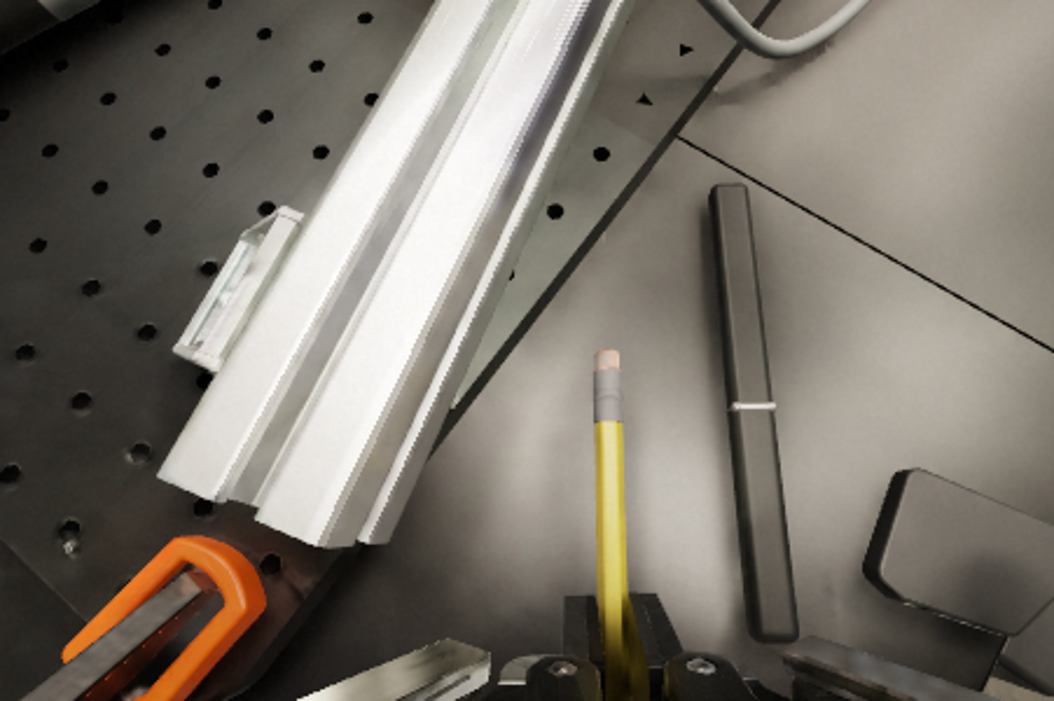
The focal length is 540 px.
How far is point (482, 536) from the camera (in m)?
0.153
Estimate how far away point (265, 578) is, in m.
0.140
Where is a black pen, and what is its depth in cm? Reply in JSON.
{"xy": [779, 601], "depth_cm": 13.8}
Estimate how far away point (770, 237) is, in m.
0.177
